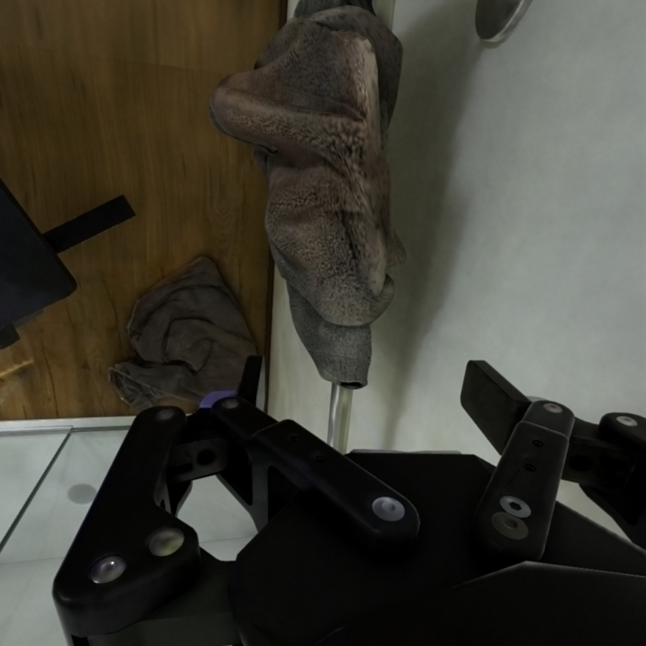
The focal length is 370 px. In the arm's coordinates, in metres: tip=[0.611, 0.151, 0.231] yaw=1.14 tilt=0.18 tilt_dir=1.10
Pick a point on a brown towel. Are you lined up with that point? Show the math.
Brown towel: pixel (325, 66)
Spot straight below the gripper: (278, 263)
Offset right in the image ≈ 0.005 m
Offset up in the image ≈ 0.142 m
Image right, in the arm's axes = (cos(yaw), sin(yaw)) = (cos(1.14), sin(1.14)) = (0.418, 0.909)
Image up, in the arm's axes = (-sin(yaw), cos(yaw)) = (-0.909, 0.418)
Move = offset right × image right + offset up × image up = 0.005 × (0.418, 0.909) + 0.142 × (-0.909, 0.418) = (-0.127, 0.064) m
Target = tip + move = (0.611, 0.151) + (-0.127, 0.064) = (0.484, 0.215) m
Length of the move = √((-0.127)² + 0.064²) = 0.142 m
Lined up (within 0.02 m)? 0.142 ≥ 0.02, so no
